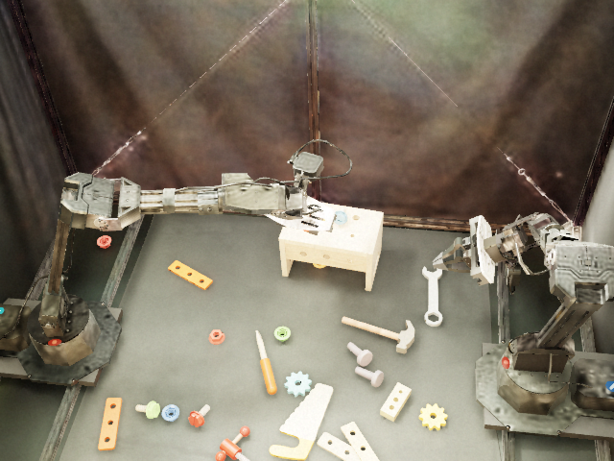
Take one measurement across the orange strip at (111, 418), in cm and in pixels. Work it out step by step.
Actual span ~ 10.9 cm
Opposite edges: (106, 450), (115, 397)
Span in the image = sqrt((115 - 106)**2 + (450 - 397)**2) = 54 px
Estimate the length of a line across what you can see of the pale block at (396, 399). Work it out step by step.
Actual span ~ 7.4 cm
Opposite edges: (386, 417), (405, 386)
Span in the image = sqrt((405 - 386)**2 + (417 - 386)**2) = 36 px
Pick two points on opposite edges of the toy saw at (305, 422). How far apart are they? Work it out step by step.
Actual span ~ 6.1 cm
Opposite edges: (290, 415), (318, 429)
Span in the image = sqrt((318 - 290)**2 + (429 - 415)**2) = 31 px
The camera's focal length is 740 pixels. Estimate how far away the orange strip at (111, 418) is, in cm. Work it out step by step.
Distance from the camera = focal length * actual span / span in the image = 740 * 10.9 / 54 = 149.4 cm
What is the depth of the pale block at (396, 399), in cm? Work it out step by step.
Distance from the camera = focal length * actual span / span in the image = 740 * 7.4 / 36 = 152.1 cm
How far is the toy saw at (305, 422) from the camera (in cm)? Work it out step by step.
Distance from the camera = focal length * actual span / span in the image = 740 * 6.1 / 31 = 145.6 cm
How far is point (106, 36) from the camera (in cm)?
151.8
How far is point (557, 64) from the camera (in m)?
1.42
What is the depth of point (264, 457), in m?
1.39
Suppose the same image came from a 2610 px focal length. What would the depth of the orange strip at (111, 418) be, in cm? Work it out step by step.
Distance from the camera = focal length * actual span / span in the image = 2610 * 10.9 / 54 = 526.8 cm
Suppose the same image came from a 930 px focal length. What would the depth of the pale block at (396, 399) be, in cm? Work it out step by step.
Distance from the camera = focal length * actual span / span in the image = 930 * 7.4 / 36 = 191.2 cm
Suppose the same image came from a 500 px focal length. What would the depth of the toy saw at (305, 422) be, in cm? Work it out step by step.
Distance from the camera = focal length * actual span / span in the image = 500 * 6.1 / 31 = 98.4 cm
